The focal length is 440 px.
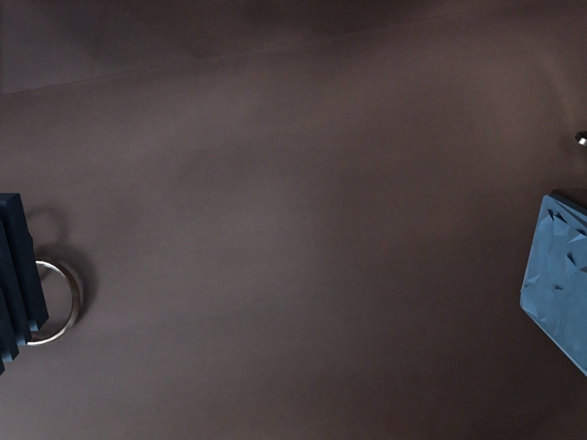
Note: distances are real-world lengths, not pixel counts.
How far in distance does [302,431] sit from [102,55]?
11.0 cm

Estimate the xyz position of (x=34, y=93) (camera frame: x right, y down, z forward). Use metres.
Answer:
(-0.070, -0.034, 0.118)

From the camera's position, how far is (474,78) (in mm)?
122

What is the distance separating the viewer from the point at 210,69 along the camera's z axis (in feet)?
0.394

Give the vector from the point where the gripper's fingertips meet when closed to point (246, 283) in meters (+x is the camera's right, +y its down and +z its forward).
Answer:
(-0.011, 0.011, 0.041)

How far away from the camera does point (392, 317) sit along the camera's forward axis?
0.120 metres

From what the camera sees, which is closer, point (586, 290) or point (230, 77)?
point (586, 290)

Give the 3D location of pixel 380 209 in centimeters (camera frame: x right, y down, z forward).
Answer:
(2.4, -0.3, 12.0)

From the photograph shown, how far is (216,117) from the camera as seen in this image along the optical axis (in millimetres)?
120

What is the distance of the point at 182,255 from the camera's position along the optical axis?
0.118 m

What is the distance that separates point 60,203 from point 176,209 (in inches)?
1.22

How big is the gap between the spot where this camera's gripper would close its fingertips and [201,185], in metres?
0.050

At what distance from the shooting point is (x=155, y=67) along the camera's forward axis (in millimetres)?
119

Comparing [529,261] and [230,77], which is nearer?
[529,261]

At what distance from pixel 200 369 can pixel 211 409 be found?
0.037 feet

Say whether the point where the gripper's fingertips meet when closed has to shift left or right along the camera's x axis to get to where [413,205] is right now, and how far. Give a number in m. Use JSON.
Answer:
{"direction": "right", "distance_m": 0.035}

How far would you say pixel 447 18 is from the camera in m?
0.123

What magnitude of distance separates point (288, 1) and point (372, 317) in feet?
0.269

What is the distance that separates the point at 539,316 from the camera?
7.5 cm

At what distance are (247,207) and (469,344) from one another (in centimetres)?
7.1

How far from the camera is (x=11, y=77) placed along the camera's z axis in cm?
10.9

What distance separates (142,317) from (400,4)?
10.6 centimetres

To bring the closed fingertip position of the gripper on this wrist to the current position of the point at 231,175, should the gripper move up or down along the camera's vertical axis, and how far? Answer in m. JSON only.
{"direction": "up", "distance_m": 0.018}

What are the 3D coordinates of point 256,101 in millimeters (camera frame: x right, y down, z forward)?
(-10, -32, 120)

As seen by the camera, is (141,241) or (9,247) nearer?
(9,247)
